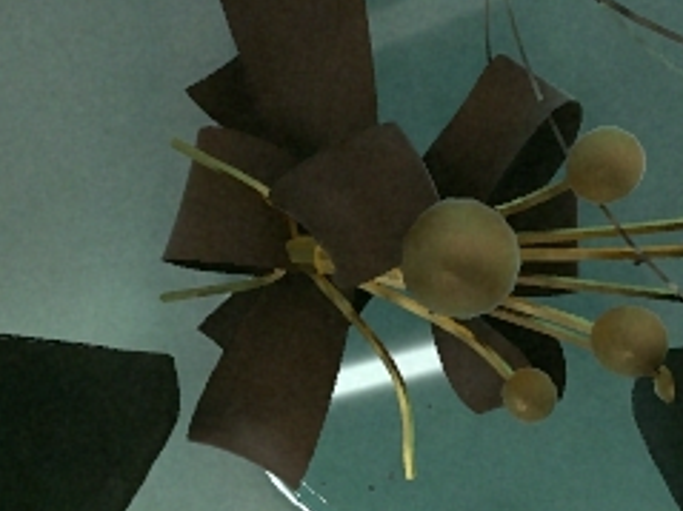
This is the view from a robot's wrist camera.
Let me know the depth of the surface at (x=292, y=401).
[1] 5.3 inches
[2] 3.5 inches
[2]
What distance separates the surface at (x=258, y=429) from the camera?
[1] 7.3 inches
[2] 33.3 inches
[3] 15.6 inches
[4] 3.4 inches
[4]
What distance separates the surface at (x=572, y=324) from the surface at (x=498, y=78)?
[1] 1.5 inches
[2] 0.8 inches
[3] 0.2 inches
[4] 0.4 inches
[1]
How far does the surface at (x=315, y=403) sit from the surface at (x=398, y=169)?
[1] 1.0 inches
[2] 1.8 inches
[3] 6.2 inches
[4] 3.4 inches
[2]
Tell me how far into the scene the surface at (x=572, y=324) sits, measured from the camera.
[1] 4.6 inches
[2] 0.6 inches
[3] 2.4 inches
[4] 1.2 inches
[3]
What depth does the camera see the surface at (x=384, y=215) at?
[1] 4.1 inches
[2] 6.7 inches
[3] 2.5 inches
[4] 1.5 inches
[3]
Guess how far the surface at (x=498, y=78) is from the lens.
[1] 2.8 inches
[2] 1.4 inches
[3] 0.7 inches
[1]
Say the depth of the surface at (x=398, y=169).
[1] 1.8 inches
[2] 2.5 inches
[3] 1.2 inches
[2]
